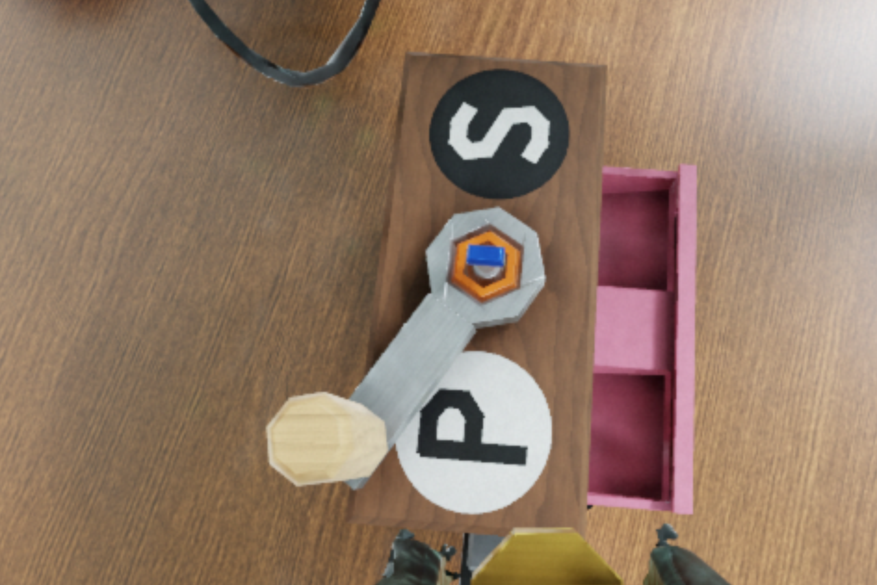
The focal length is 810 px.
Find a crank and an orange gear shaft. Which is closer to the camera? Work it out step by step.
Crank: pixel (361, 424), depth: about 15.9 cm
Orange gear shaft: pixel (510, 257), depth: about 19.9 cm
Comparison: 15.9 < 19.9
Closer: crank
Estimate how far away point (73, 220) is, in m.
0.392
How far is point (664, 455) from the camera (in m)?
0.268
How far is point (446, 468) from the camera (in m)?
0.194
